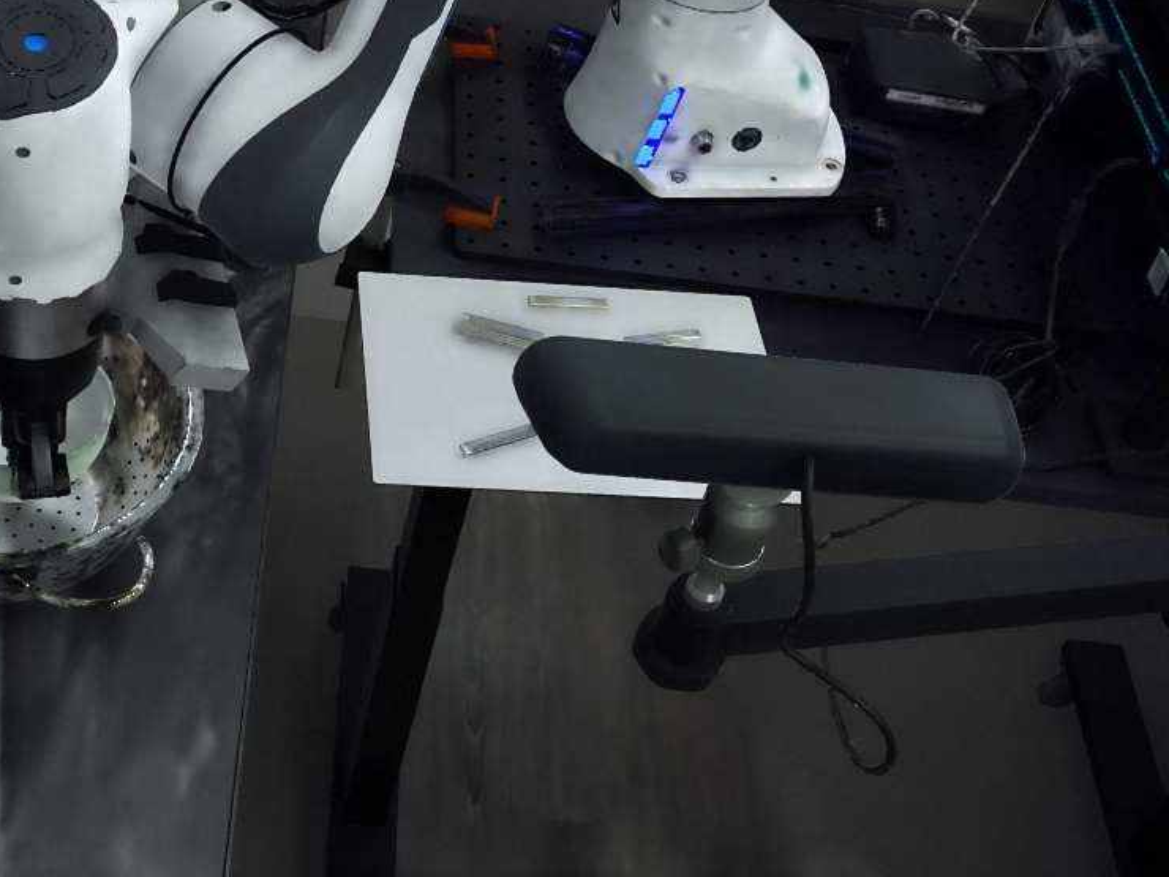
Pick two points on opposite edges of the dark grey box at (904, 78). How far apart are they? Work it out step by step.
Actual size ≈ 12.6 cm
Edges: (846, 71), (998, 90)
Apparent size = sqrt((998 - 846)^2 + (90 - 71)^2) = 153 px
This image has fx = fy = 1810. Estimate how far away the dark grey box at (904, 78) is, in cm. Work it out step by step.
Distance = focal length * actual size / apparent size = 1810 * 12.6 / 153 = 149.1 cm
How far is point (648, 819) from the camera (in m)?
2.300
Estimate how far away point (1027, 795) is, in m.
2.401
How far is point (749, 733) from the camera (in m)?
2.412
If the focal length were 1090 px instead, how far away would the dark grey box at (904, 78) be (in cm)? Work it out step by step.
Distance = focal length * actual size / apparent size = 1090 * 12.6 / 153 = 89.8 cm
